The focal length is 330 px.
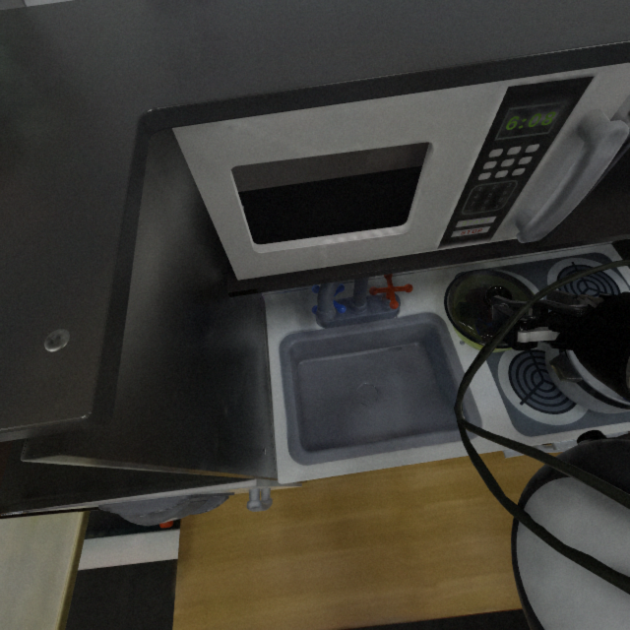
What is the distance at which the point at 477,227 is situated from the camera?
0.281 m

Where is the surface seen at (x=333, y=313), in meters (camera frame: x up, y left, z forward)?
(0.002, -0.022, 0.389)

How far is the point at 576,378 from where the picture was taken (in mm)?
388

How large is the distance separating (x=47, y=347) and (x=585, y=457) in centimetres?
20.7

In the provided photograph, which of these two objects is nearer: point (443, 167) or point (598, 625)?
point (598, 625)

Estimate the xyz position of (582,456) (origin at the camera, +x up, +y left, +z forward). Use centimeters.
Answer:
(-6.2, -11.7, 14.3)

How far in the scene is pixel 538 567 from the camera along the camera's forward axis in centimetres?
13.0

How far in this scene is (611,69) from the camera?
180 mm

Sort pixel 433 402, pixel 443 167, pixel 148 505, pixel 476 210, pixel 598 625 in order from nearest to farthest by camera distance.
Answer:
pixel 598 625 → pixel 443 167 → pixel 476 210 → pixel 148 505 → pixel 433 402

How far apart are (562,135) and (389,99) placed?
125mm

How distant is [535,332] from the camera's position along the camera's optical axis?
28.1cm

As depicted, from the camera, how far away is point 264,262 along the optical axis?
11.11 inches

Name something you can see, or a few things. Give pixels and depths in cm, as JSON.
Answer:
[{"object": "sink basin", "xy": [341, 407], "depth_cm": 51.5}, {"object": "faucet", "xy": [324, 301], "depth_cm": 36.3}, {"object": "red cross-shaped tap knob", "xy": [394, 304], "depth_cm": 44.4}]

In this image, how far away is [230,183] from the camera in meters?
0.209

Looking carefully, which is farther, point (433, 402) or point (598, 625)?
point (433, 402)

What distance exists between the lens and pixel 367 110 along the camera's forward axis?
0.593 feet

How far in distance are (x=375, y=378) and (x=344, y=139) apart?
406 millimetres

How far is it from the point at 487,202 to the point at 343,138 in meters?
0.135
